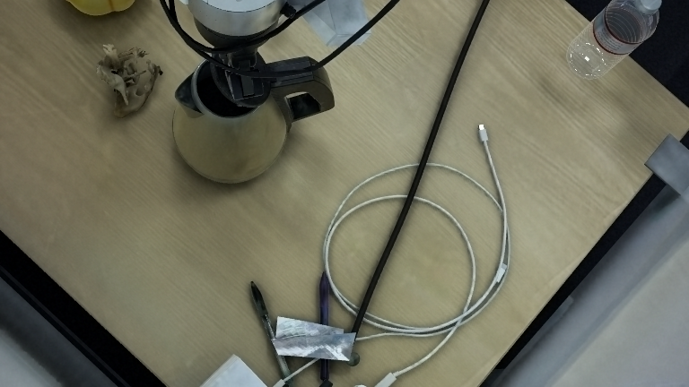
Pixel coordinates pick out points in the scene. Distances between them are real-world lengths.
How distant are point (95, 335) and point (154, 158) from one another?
862mm

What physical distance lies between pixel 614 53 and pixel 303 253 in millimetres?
462

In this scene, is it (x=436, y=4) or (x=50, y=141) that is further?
(x=436, y=4)

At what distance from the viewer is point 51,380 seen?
1105 millimetres

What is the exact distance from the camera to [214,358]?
103.8 centimetres

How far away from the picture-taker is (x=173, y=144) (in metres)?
1.089

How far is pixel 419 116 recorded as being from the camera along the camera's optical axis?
3.738 ft

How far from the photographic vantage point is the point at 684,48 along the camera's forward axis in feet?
7.048

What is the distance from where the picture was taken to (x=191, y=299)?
3.444 ft

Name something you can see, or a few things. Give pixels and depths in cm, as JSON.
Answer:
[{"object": "crumpled brown scrap", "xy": [109, 63], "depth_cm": 104.8}, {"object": "white charging cable", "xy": [383, 382], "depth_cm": 103.3}, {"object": "thin white cable", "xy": [504, 270], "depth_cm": 109.8}, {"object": "black pen", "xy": [257, 299], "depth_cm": 104.8}, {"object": "purple pen", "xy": [323, 319], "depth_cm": 105.4}, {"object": "clear water bottle", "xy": [599, 39], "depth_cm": 108.0}]

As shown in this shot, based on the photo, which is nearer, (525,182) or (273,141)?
(273,141)

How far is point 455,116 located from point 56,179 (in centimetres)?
51.2

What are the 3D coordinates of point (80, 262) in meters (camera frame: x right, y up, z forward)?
(-0.317, -0.082, 1.043)

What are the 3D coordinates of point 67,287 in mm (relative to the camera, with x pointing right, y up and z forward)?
(-330, -112, 1034)

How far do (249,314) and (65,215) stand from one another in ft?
0.835

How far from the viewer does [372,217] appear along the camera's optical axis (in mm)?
1101

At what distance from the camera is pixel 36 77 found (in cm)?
108.5

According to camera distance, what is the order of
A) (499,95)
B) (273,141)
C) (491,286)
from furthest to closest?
(499,95) > (491,286) > (273,141)
